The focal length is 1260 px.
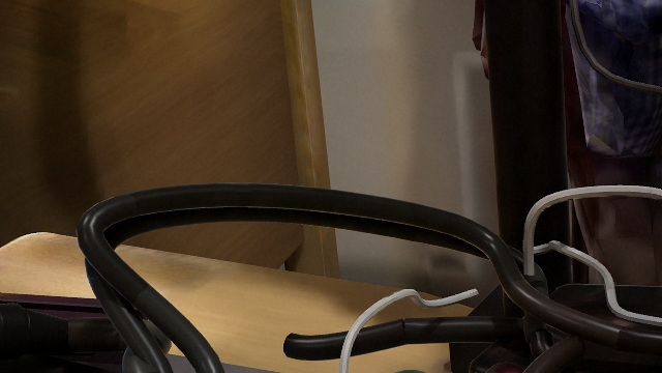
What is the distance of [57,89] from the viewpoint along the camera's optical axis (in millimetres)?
1192

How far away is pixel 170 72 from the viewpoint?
1396 millimetres

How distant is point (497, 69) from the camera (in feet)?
1.912

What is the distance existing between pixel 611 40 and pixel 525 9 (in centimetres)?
88.8

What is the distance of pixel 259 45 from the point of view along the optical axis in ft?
5.286

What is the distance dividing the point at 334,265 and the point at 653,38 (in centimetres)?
63.4

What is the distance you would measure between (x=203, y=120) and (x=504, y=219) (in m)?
0.901

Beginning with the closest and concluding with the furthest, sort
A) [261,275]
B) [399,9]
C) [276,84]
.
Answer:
1. [261,275]
2. [276,84]
3. [399,9]

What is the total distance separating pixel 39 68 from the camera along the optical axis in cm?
116.4

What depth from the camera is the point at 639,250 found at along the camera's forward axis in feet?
5.154

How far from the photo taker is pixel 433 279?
2162 mm

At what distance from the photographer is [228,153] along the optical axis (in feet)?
5.056

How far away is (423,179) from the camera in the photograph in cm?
210.0

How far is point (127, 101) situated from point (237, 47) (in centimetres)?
27.0

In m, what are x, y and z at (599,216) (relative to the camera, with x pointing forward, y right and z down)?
(1.568, 0.335, 0.037)

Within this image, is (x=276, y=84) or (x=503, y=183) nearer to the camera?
(x=503, y=183)

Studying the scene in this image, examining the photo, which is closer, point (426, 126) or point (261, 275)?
point (261, 275)

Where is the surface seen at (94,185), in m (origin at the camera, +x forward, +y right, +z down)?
(1.261, -0.237, -0.001)

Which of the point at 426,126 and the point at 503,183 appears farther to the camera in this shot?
the point at 426,126

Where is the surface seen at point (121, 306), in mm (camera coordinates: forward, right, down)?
(490, -82, 47)

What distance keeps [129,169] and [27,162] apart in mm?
184

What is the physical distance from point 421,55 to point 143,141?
2.543 ft

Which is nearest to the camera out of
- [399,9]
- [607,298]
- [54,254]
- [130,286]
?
[130,286]
